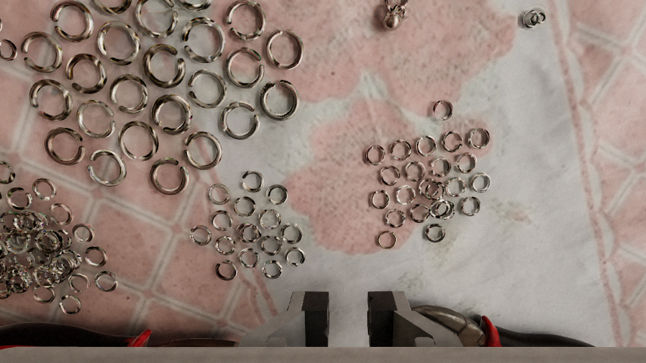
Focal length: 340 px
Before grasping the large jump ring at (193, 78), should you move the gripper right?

No.

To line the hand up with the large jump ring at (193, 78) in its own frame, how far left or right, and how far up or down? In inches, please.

Left by 2.4 in, up by 3.6 in.

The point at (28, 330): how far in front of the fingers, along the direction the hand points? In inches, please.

0.2 in.

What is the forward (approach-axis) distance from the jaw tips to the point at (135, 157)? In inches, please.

0.6 in.

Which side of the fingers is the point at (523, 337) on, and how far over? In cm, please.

Right by 8.3 cm.

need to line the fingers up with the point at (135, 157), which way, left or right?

Left.

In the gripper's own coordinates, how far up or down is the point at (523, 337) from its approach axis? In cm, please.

Down by 2.4 cm.

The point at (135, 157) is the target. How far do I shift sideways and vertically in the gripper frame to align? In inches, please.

Left by 3.5 in, up by 2.4 in.

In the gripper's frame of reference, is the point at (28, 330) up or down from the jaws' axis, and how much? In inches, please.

Down by 0.6 in.

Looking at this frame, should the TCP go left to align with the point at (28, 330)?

Yes.

